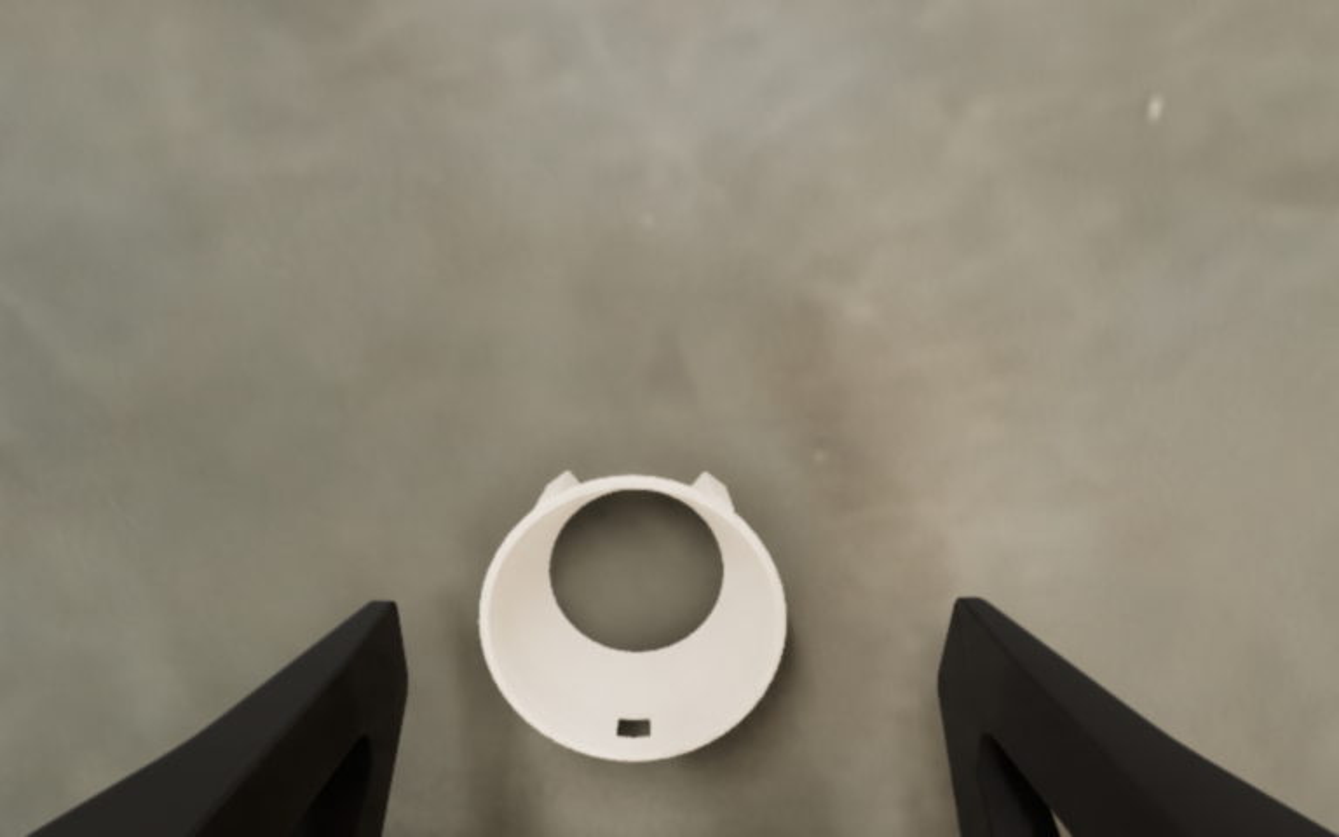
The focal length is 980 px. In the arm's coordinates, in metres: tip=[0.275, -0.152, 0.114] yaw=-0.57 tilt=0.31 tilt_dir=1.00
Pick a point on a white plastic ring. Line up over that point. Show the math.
White plastic ring: pixel (733, 666)
Spot straight below the gripper: (670, 555)
Error right in the picture ~ 0.008 m
Error up in the picture ~ -0.011 m
Picture right, in the arm's axes = (cos(yaw), sin(yaw)) = (cos(-0.57), sin(-0.57)) = (0.842, -0.540)
Picture up, in the arm's axes = (-sin(yaw), cos(yaw)) = (0.540, 0.842)
Move = error right * picture right + error up * picture up = 0.008 * (0.842, -0.540) + (-0.011) * (0.540, 0.842) = (0.001, -0.014) m
Goal = tip + move = (0.275, -0.152) + (0.001, -0.014) = (0.276, -0.166) m
Distance to move = sqrt(0.001**2 + (-0.014)**2) = 0.014 m
Lined up before the move (within 0.02 m)? 0.014 < 0.02, so yes
